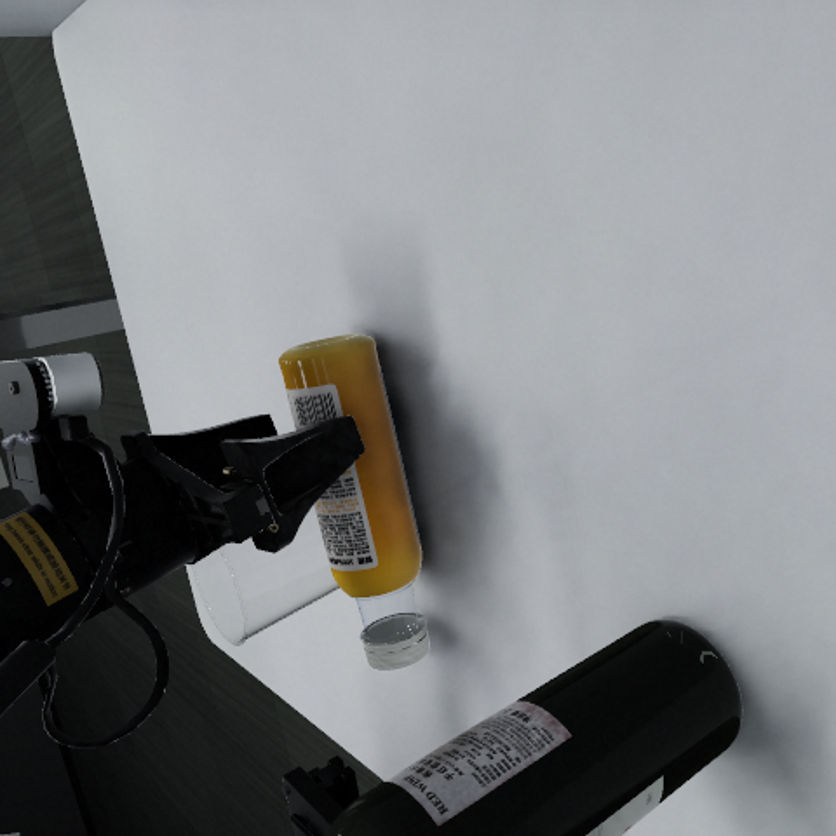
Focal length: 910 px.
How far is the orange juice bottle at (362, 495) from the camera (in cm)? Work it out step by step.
True span ≈ 17.7 cm
Endpoints: (323, 339), (398, 640)
Span in the image = sqrt((398 - 323)^2 + (640 - 339)^2) = 310 px
Distance from the camera = focal length * true span / span in the image = 910 * 17.7 / 310 = 52.0 cm
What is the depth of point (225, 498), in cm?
39.0
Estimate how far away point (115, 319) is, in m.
2.067
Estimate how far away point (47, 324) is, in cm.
197.9
